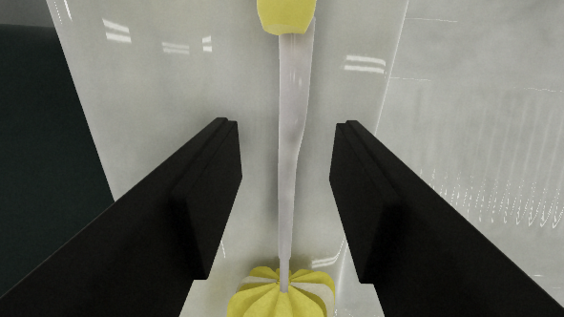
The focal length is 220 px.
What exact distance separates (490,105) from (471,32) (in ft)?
0.230

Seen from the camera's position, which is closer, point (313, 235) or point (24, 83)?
point (313, 235)

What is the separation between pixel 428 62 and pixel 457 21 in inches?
2.11

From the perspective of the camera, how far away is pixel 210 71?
0.276 feet

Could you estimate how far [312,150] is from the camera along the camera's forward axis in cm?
10.6

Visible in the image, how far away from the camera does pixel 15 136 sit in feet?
0.744

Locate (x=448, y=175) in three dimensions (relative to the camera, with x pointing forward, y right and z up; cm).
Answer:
(19.4, 15.1, -1.5)

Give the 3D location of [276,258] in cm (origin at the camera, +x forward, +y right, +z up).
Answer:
(13.5, -0.4, -6.3)

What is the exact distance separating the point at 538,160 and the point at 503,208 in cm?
5.2

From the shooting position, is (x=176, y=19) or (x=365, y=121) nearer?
(x=176, y=19)

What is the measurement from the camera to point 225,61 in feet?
0.276

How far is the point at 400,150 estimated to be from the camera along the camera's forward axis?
0.627 feet

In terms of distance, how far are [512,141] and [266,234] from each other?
23.1 centimetres

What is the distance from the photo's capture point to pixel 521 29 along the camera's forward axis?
19.6cm

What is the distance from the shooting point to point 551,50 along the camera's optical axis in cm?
19.5

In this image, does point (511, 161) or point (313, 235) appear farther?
point (511, 161)

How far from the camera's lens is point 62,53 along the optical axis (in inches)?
12.98
